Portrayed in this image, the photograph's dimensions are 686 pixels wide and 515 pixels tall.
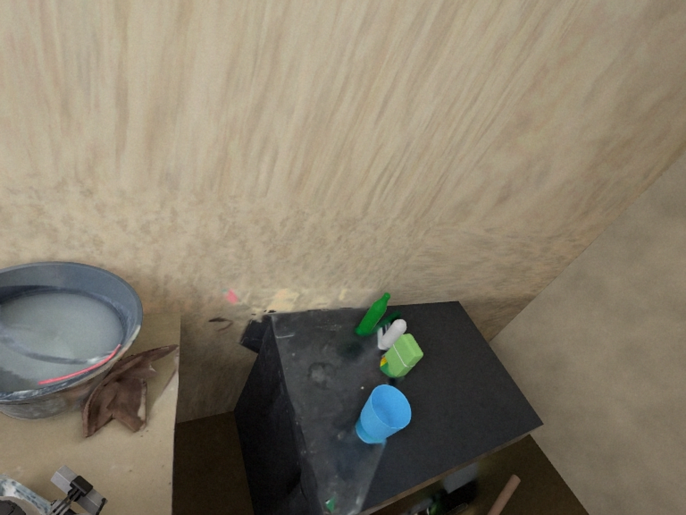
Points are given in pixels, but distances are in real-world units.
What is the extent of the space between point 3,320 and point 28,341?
69 mm

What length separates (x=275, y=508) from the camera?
3.543 feet

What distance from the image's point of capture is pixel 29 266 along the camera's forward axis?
67.4 centimetres

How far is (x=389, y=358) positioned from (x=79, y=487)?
2.819 ft

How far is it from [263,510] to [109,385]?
31.13 inches

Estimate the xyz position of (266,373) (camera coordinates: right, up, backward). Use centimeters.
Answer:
(-26.3, -39.8, -116.7)

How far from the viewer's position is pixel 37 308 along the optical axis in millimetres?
680

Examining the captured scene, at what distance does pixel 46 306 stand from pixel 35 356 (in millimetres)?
118

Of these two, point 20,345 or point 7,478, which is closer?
point 7,478

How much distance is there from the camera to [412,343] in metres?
1.093

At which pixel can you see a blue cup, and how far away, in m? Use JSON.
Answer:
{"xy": [375, 420], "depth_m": 0.895}

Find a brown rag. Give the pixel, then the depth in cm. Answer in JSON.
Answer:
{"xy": [131, 406], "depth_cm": 69.8}

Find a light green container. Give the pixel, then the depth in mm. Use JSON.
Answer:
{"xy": [401, 358], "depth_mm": 1102}

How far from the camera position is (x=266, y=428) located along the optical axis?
1.158 metres

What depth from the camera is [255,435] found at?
1255 mm

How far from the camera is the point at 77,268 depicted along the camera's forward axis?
0.717 m

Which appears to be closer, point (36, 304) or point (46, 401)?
point (46, 401)

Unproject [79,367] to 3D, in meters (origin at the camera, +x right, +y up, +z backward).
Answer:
(-0.489, -0.204, -0.629)

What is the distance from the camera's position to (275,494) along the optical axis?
1.082 meters

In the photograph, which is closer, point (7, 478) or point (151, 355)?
point (7, 478)
